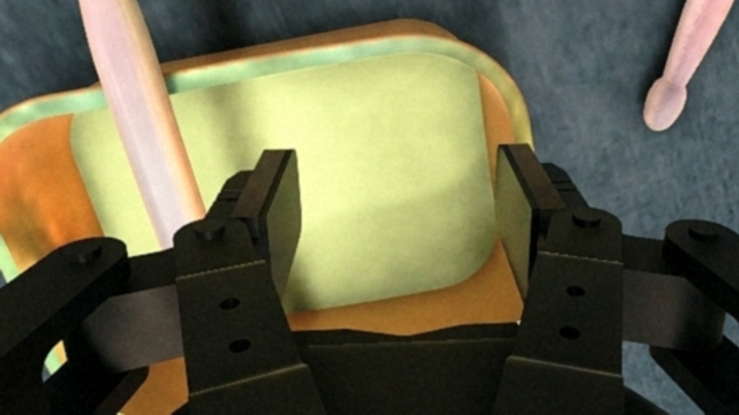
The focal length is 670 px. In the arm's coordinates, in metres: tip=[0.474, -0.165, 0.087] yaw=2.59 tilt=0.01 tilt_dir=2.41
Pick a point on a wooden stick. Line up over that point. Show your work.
Wooden stick: pixel (700, 24)
Where the gripper would land: (392, 81)
Gap right in the picture ≈ 0.108 m
Gap up in the picture ≈ 0.022 m
Picture right, in the arm's axes = (cos(yaw), sin(yaw)) = (cos(2.59), sin(2.59)) = (-0.852, 0.524)
Picture up, in the arm's axes = (-sin(yaw), cos(yaw)) = (-0.524, -0.852)
Move = gap right · picture right + gap up · picture up = 0.108 · (-0.852, 0.524) + 0.022 · (-0.524, -0.852) = (-0.104, 0.038) m
Goal = tip + move = (0.474, -0.165) + (-0.104, 0.038) = (0.370, -0.127) m
Distance to move = √((-0.104)² + 0.038²) = 0.111 m
Lined up to begin with (within 0.02 m)? 0.111 ≥ 0.02, so no
